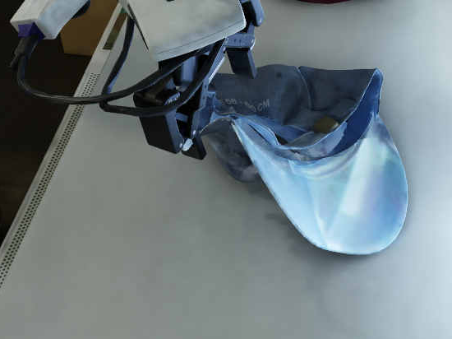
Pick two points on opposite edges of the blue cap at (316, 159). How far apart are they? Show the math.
Physical size ≈ 17.0 cm
Opposite edges: (215, 155), (401, 163)
Apparent size = √((401 - 215)² + (163 - 155)²) = 186 px
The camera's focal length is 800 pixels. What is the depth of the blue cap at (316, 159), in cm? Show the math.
Distance from the camera = focal length · physical size / apparent size = 800 · 17.0 / 186 = 73.1 cm
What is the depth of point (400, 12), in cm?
89.6
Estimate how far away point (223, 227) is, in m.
0.707
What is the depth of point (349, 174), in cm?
72.8
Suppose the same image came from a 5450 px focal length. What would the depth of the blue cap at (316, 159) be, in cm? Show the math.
Distance from the camera = focal length · physical size / apparent size = 5450 · 17.0 / 186 = 498.1 cm
